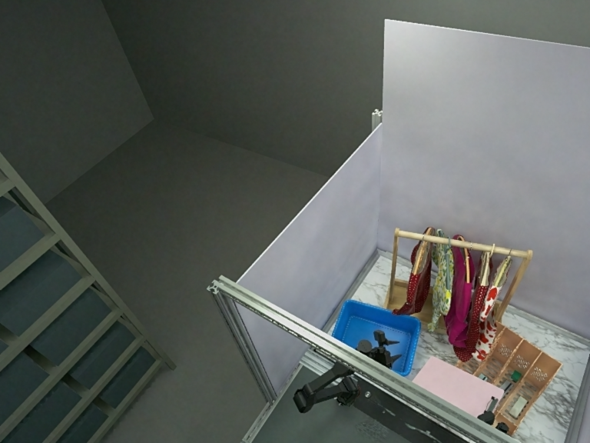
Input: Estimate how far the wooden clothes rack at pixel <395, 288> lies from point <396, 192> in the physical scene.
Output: 0.57 m
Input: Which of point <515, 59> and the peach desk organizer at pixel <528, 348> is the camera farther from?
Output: The peach desk organizer at pixel <528, 348>
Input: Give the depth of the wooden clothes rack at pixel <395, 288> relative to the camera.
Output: 2.36 m
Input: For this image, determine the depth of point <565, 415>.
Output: 1.84 m
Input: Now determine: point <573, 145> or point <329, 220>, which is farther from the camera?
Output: Point <329, 220>
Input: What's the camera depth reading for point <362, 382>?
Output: 2.05 m
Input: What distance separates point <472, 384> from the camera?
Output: 1.72 m
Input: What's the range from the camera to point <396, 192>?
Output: 2.11 m
